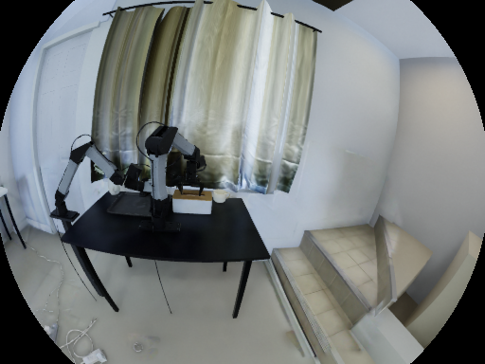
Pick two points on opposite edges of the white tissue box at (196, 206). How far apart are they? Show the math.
True size ~ 21.6 cm
Endpoints: (172, 205), (211, 207)
Size in the image = sqrt((211 - 172)**2 + (207 - 205)**2) = 39 px
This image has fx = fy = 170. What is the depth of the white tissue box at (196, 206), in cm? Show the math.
Depth = focal length * true size / size in the image = 170 * 21.6 / 39 = 94.2 cm
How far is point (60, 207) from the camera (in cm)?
51.7
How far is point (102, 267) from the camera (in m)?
1.027
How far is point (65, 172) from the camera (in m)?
0.510
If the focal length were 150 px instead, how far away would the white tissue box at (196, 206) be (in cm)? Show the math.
Depth = focal length * true size / size in the image = 150 * 21.6 / 39 = 83.1 cm
